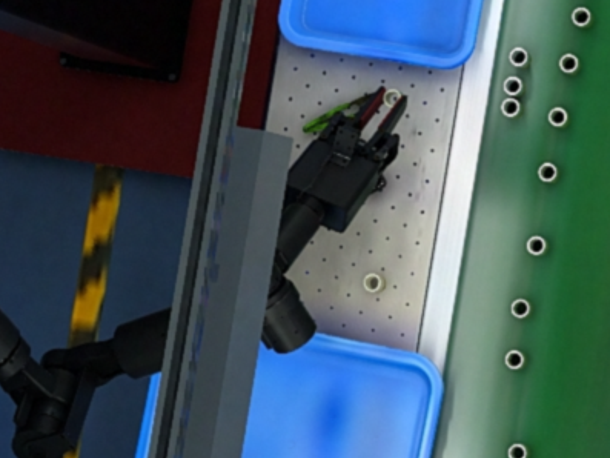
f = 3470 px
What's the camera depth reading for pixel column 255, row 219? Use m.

3.74 metres from the camera.

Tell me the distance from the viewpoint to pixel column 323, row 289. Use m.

About 4.49 metres from the camera.

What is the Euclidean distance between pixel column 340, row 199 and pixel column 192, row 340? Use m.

It's about 0.57 metres.

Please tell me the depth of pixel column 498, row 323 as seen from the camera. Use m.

Maybe 4.44 metres.

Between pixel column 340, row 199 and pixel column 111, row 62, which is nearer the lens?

Pretty sure it's pixel column 340, row 199.

